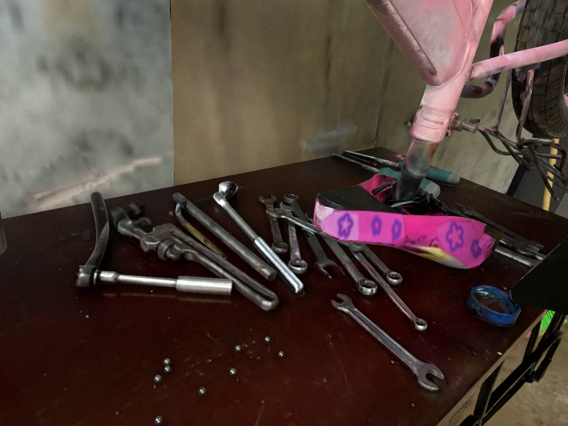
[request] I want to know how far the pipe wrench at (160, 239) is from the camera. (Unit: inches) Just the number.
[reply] 15.4
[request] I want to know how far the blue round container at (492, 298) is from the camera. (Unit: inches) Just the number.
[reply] 14.7
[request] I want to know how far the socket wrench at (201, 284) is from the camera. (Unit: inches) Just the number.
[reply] 13.1
